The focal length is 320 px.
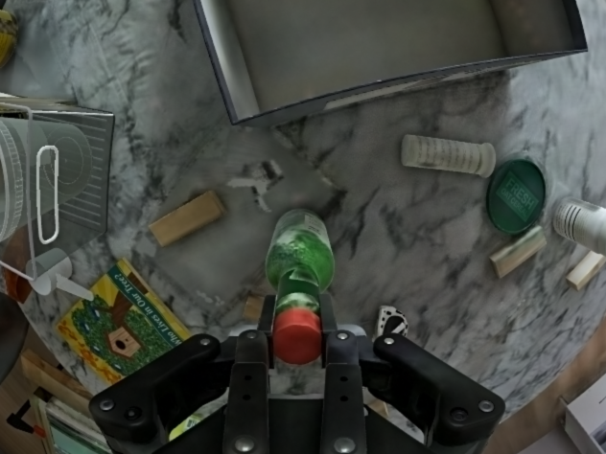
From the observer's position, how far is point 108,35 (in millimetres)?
252

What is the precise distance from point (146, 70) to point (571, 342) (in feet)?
2.28

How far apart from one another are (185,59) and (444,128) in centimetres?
26.0

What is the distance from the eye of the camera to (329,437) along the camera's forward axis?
7.2cm

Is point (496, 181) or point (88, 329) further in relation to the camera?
point (88, 329)

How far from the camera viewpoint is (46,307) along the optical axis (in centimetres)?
35.4

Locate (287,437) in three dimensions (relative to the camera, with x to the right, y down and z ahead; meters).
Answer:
(-0.004, 0.060, 0.078)

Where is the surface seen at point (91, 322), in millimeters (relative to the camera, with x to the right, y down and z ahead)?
(-276, 129, 347)

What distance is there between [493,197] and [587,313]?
0.31 m

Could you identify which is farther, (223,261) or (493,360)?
(493,360)

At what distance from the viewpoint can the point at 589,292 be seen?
1.128 feet

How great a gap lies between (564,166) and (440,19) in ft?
0.74

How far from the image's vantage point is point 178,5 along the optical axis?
0.25 m

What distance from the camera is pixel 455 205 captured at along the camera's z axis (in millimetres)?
306

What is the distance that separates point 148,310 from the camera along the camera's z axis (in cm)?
33.7

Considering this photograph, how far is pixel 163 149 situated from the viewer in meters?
0.29

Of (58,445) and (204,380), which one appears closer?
(204,380)
